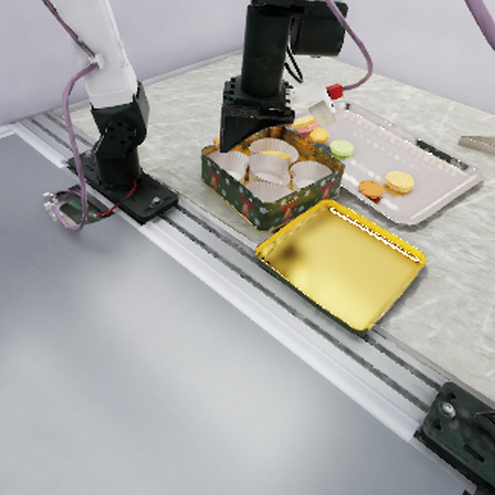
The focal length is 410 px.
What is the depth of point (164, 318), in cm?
47.8
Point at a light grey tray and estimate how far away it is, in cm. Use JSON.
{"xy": [358, 124], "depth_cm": 86.4}
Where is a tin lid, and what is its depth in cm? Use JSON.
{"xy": [324, 268], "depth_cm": 55.4}
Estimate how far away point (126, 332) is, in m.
0.462
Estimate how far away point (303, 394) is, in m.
0.421
